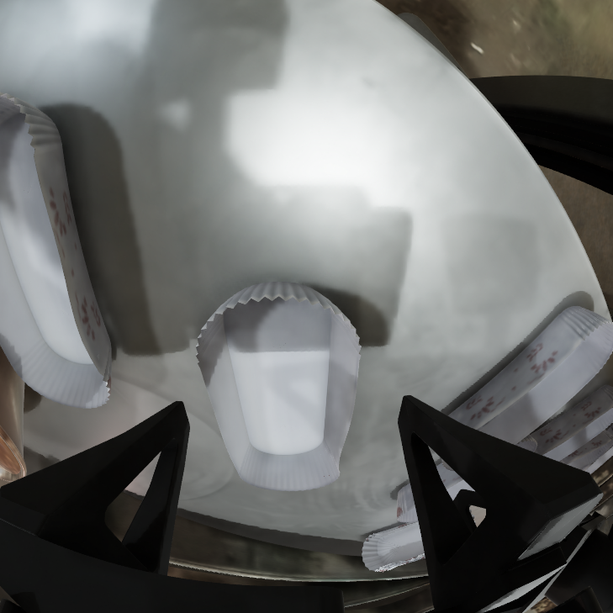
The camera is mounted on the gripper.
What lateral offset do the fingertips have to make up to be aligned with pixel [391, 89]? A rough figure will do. Right: 3 cm
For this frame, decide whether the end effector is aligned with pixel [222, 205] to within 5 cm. Nope
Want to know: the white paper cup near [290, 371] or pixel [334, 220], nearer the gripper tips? The white paper cup near [290, 371]
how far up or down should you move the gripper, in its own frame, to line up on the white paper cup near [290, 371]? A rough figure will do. Down: 1 cm
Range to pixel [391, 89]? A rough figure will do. 9 cm
